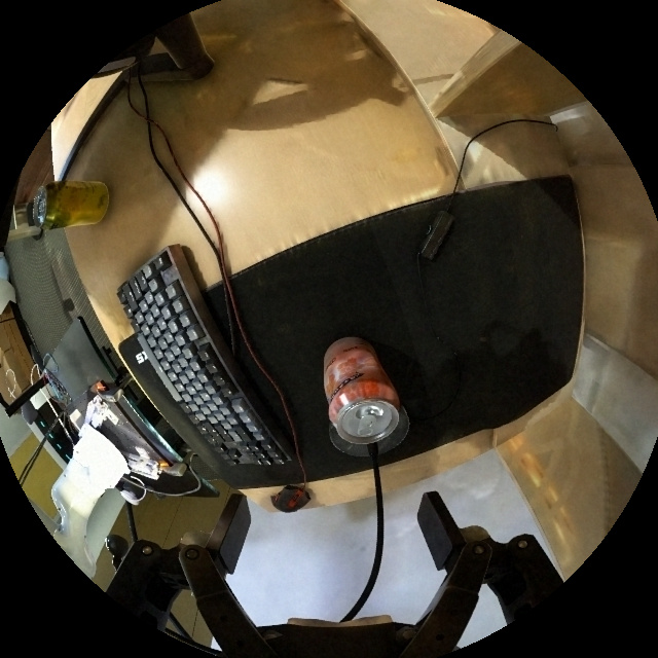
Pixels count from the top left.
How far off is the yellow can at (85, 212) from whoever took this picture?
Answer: around 17.2 cm
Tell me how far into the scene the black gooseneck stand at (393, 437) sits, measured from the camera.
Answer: around 32.9 cm
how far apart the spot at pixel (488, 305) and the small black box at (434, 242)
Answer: around 11.8 cm
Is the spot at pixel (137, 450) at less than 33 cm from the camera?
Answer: no
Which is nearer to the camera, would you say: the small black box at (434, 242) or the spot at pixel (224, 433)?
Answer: the small black box at (434, 242)
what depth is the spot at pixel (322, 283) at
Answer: around 26.4 cm
